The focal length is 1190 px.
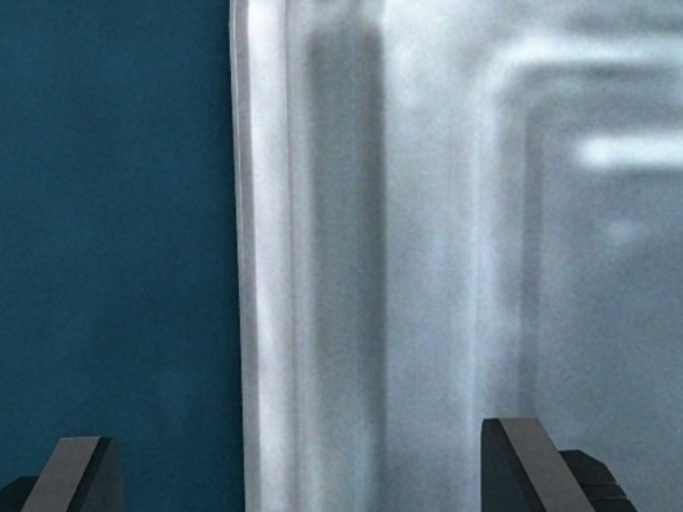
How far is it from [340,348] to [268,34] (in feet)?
0.176

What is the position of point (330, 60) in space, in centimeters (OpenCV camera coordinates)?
(-0.2, -3.0, 18.3)

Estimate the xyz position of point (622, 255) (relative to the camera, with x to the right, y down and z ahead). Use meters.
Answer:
(0.048, 0.000, 0.200)

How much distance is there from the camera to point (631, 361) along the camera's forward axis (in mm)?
205

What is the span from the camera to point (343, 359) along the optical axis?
0.647 feet

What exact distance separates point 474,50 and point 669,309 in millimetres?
56

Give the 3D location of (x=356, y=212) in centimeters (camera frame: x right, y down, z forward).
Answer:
(0.2, -0.7, 19.5)

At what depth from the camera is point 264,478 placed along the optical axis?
18.9 cm

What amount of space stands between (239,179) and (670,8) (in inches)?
2.95

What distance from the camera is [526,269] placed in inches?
7.88

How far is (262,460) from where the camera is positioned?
0.188 meters

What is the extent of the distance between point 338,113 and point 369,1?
0.060ft

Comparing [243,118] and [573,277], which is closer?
[243,118]

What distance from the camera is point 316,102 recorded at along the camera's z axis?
7.11 inches

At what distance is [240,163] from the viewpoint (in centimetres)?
17.7

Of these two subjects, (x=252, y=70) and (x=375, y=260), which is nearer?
(x=252, y=70)

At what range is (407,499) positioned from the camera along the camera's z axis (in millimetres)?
209

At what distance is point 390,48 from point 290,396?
0.058 metres

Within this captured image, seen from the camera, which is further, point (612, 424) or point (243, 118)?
point (612, 424)

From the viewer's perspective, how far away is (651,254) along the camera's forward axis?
0.201m

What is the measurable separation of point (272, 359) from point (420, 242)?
1.30 inches
